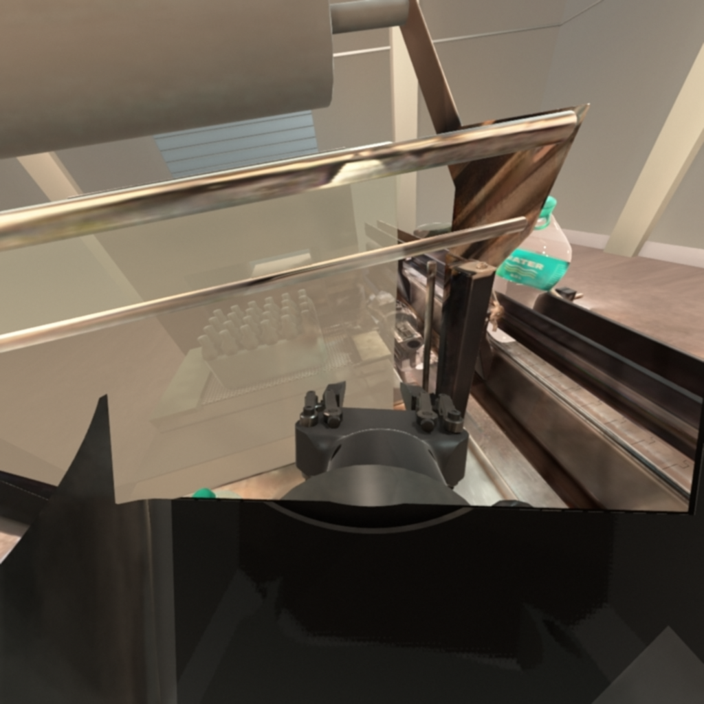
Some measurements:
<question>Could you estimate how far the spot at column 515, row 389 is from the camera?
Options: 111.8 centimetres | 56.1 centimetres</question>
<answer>56.1 centimetres</answer>
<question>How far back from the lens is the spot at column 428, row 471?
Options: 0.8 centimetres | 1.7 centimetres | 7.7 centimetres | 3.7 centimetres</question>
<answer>7.7 centimetres</answer>
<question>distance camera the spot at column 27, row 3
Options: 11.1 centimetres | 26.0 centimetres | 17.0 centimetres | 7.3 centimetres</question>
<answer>26.0 centimetres</answer>
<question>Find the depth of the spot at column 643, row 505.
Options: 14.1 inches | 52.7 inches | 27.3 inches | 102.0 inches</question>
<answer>14.1 inches</answer>
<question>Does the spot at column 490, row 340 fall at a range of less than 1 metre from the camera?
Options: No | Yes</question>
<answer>Yes</answer>
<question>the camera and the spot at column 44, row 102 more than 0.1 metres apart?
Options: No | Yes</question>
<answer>Yes</answer>
